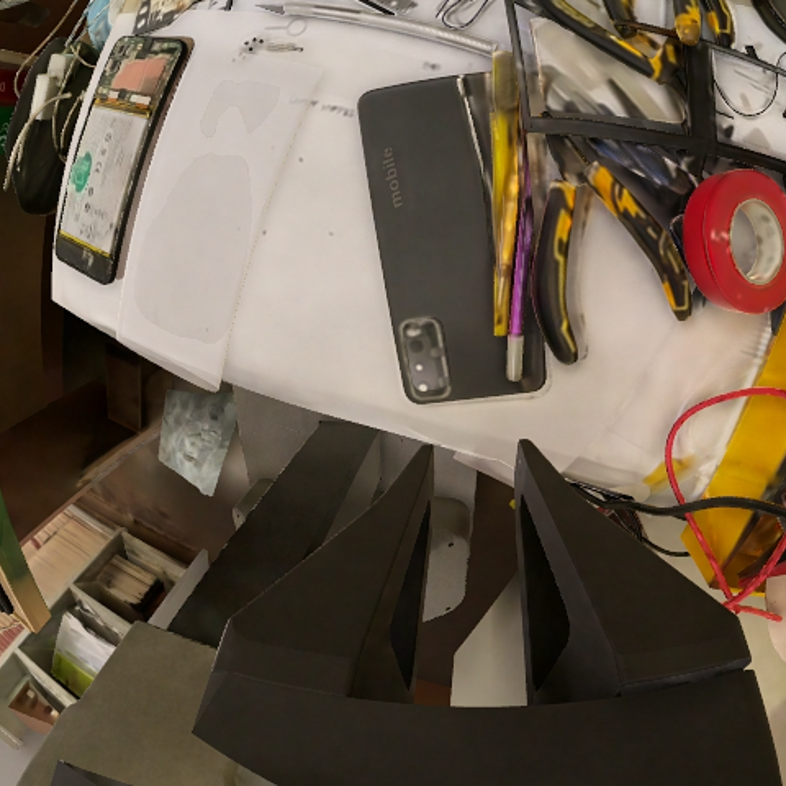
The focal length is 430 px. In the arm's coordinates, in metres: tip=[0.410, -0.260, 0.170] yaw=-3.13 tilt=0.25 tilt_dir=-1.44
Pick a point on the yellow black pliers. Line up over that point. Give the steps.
Yellow black pliers: pixel (555, 221)
Where the gripper would land: (478, 356)
Error right in the image ≈ 0.034 m
Error up in the image ≈ 0.068 m
Image right, in the arm's axes = (cos(yaw), sin(yaw)) = (cos(-3.13), sin(-3.13)) = (-1.000, -0.012)
Image up, in the arm's axes = (-sin(yaw), cos(yaw)) = (0.012, -1.000)
Move = error right × image right + error up × image up = 0.034 × (-1.000, -0.012) + 0.068 × (0.012, -1.000) = (-0.033, -0.068) m
Goal = tip + move = (0.410, -0.260) + (-0.033, -0.068) = (0.377, -0.328) m
Length of the move = √((-0.033)² + (-0.068)²) = 0.076 m
Lined up before moving (within 0.02 m)? 0.076 ≥ 0.02, so no
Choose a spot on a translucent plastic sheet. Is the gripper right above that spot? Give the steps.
Translucent plastic sheet: pixel (233, 143)
Where the gripper would land: (478, 356)
Error right in the image ≈ -0.126 m
Error up in the image ≈ 0.116 m
Image right, in the arm's axes = (cos(yaw), sin(yaw)) = (cos(-3.13), sin(-3.13)) = (-1.000, -0.012)
Image up, in the arm's axes = (-sin(yaw), cos(yaw)) = (0.012, -1.000)
Move = error right × image right + error up × image up = -0.126 × (-1.000, -0.012) + 0.116 × (0.012, -1.000) = (0.127, -0.114) m
Goal = tip + move = (0.410, -0.260) + (0.127, -0.114) = (0.537, -0.374) m
Length of the move = √(0.127² + (-0.114)²) = 0.171 m
Lined up (within 0.02 m)? 0.171 ≥ 0.02, so no
